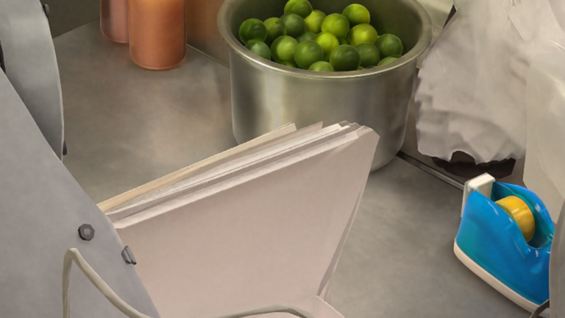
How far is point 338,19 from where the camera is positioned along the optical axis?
144.6cm

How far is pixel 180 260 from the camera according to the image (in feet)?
3.21

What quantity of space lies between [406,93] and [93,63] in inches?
12.64

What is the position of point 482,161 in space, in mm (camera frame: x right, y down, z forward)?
(168, 2, 1404)

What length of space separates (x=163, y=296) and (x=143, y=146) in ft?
1.52

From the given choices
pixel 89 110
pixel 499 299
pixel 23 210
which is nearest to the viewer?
pixel 23 210

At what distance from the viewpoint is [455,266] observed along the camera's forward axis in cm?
132.0

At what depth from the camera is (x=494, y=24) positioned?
1.35 metres

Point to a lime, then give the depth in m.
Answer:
(279, 45), 1.431 m

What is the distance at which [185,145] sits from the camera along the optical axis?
144.8cm

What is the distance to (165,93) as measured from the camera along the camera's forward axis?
59.74 inches

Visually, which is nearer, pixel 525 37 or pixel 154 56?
pixel 525 37

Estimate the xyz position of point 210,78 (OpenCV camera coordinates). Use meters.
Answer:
(-0.067, -0.075, 1.543)

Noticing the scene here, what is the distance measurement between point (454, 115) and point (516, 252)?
167mm

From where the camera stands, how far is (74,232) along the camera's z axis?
0.52 meters

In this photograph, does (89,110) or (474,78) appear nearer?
(474,78)

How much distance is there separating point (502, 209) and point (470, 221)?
0.113ft

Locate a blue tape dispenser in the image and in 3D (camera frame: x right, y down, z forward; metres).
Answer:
(480,245), at (0.154, 0.067, 1.296)

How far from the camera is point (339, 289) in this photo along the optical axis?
4.229 feet
